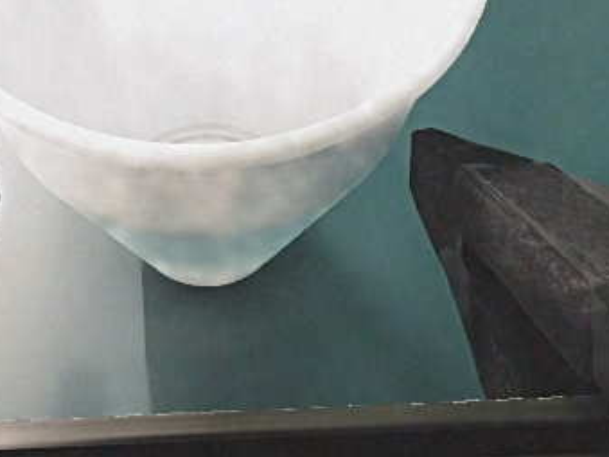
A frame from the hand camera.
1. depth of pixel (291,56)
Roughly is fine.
18 centimeters
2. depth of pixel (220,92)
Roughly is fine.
19 centimeters
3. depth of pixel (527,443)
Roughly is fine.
9 centimeters
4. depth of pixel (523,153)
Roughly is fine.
21 centimeters
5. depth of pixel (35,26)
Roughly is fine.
16 centimeters
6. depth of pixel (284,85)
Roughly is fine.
19 centimeters
